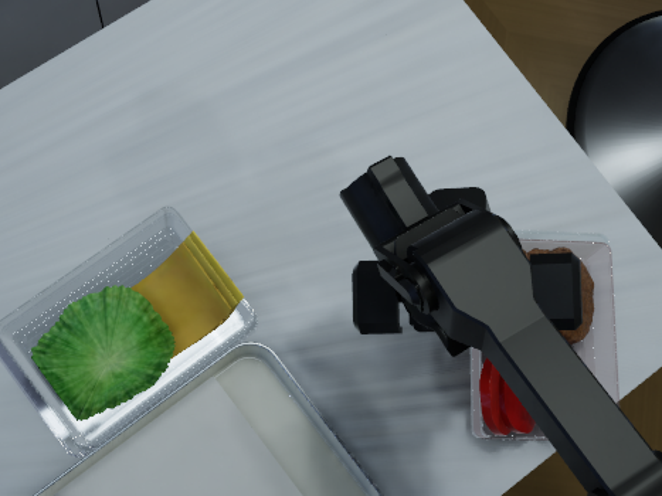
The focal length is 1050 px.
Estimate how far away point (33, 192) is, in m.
1.012
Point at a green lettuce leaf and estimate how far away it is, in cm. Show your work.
Location: (98, 342)
Opposite edges: (52, 386), (157, 312)
Apparent size = √((157 - 52)² + (386 - 312)²) = 128 px
True size ≈ 11.1 cm
Distance from the camera = focal length × true size / apparent size = 1050 × 11.1 / 128 = 91.1 cm
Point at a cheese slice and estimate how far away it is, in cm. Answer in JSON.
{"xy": [227, 278], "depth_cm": 92.9}
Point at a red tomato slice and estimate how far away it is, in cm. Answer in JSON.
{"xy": [486, 384], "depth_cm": 94.5}
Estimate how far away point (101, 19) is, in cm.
160.8
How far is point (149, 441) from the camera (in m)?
0.963
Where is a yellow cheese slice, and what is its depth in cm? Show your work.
Location: (183, 306)
Opposite edges: (155, 269), (203, 337)
Apparent size = √((203 - 155)² + (337 - 269)²) = 83 px
True size ≈ 7.6 cm
Distance from the camera = focal length × true size / apparent size = 1050 × 7.6 / 83 = 96.1 cm
